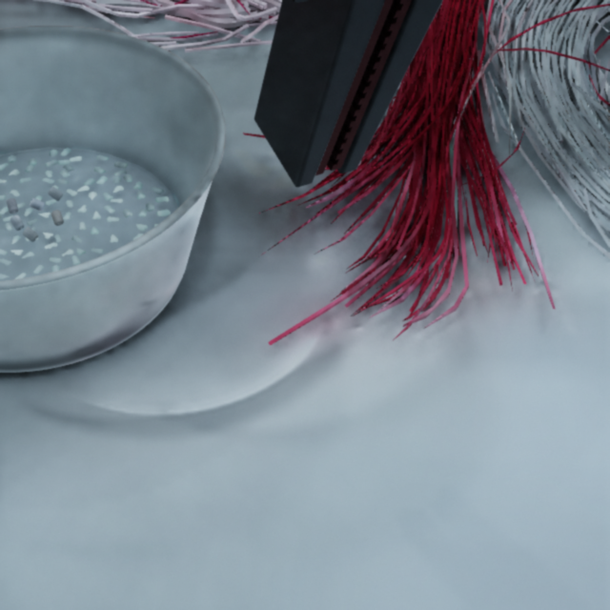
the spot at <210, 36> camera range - 53.6 centimetres.
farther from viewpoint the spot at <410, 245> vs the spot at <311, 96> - The spot at <410, 245>.
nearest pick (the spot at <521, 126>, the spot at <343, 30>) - The spot at <343, 30>.
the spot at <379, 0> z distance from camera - 29.3 centimetres.
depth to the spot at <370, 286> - 42.8 centimetres.
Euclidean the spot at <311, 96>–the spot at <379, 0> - 3.4 centimetres.
